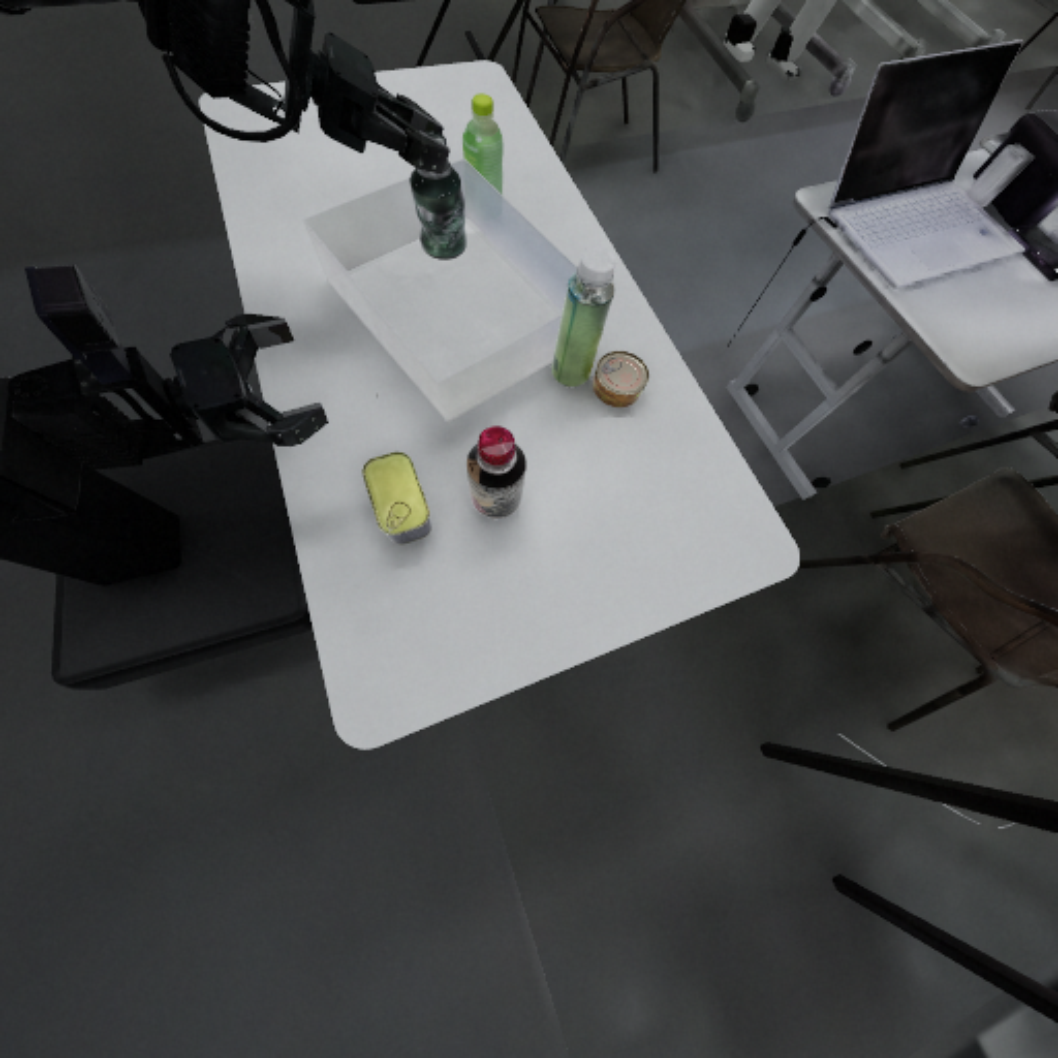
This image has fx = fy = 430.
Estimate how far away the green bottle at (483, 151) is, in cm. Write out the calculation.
True size ~ 6.1 cm
Endpoints: (462, 151), (503, 151)
Size in the image = 503 - 462 = 41 px
Distance = focal length * true size / size in the image = 430 * 6.1 / 41 = 64.0 cm
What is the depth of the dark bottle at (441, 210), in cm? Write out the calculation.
True size ~ 6.2 cm
Endpoints: (417, 215), (464, 207)
Size in the image = sqrt((464 - 417)**2 + (215 - 207)**2) = 48 px
Distance = focal length * true size / size in the image = 430 * 6.2 / 48 = 55.5 cm
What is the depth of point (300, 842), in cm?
105.5
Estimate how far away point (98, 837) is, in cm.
103.3
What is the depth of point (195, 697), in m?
1.152
